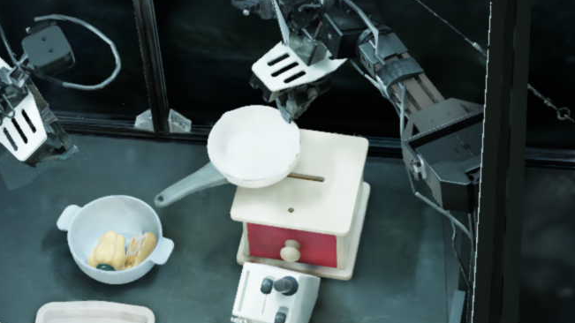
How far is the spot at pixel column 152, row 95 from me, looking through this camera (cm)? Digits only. 239
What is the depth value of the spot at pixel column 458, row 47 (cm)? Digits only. 229
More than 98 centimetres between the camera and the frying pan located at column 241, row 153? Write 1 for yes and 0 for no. 1
